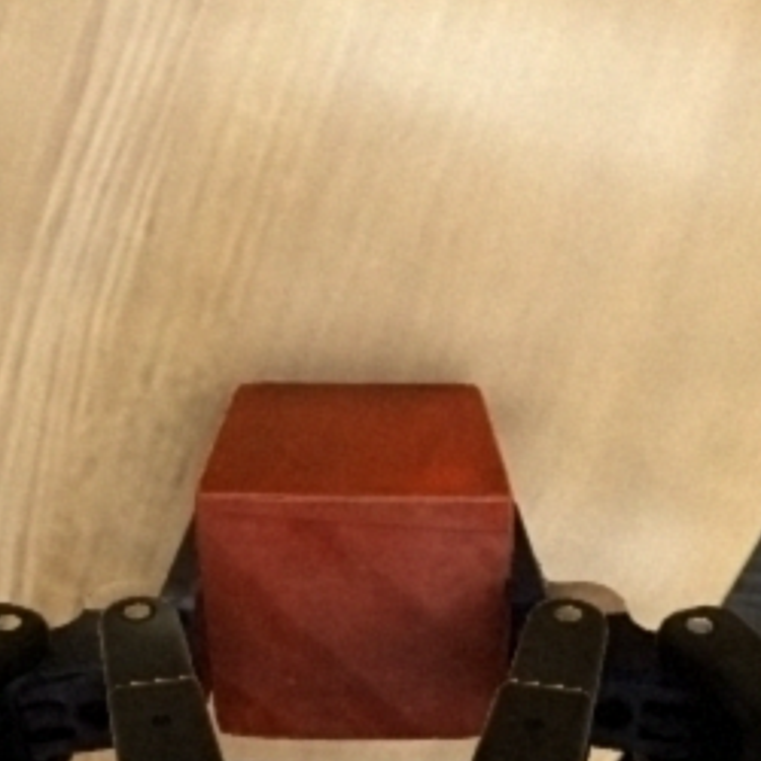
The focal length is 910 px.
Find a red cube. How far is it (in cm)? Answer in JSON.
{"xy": [403, 564], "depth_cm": 13.5}
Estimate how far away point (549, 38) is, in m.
0.173
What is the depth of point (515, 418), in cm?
18.8
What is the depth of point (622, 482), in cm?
19.1
